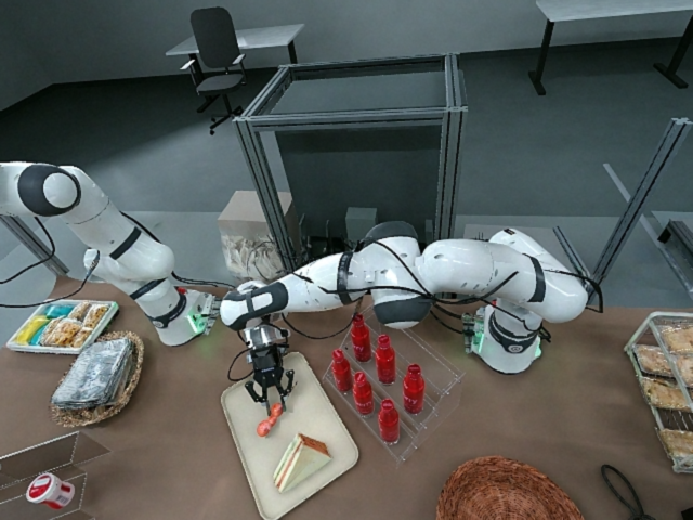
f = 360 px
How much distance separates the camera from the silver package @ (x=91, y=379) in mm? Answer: 1099mm
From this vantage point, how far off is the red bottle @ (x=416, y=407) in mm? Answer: 867mm
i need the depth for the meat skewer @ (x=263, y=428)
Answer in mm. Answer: 954mm
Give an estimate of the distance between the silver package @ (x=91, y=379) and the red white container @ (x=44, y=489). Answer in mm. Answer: 357mm
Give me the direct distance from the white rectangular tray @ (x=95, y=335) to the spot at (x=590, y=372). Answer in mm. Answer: 1559mm
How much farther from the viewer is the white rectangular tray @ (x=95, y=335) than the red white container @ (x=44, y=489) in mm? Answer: 468mm
